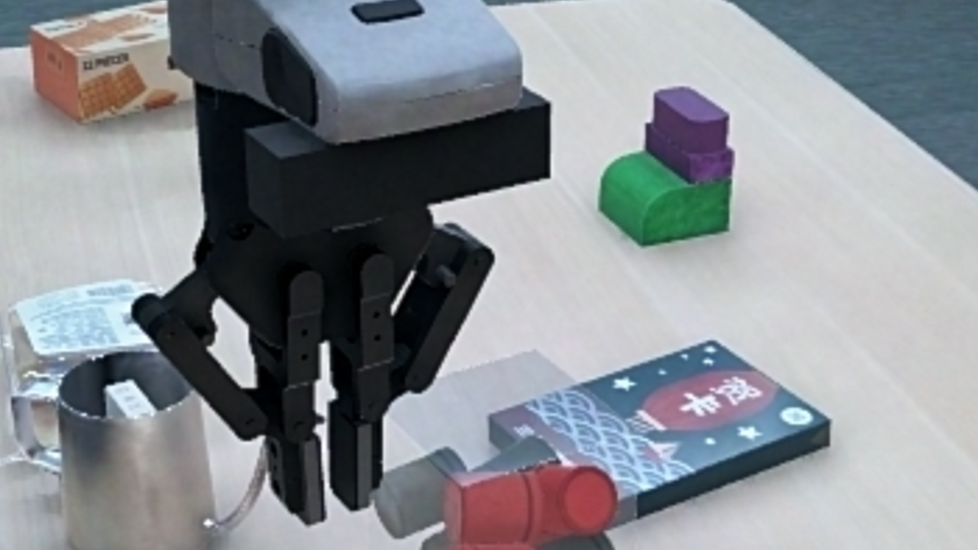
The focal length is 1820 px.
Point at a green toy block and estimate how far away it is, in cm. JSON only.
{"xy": [632, 177], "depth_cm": 116.0}
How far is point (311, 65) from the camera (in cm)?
51.2
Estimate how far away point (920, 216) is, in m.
1.191
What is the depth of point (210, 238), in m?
0.601
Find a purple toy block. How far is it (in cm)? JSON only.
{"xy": [697, 152], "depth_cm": 113.3}
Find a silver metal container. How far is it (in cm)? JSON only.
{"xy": [155, 503], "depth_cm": 82.0}
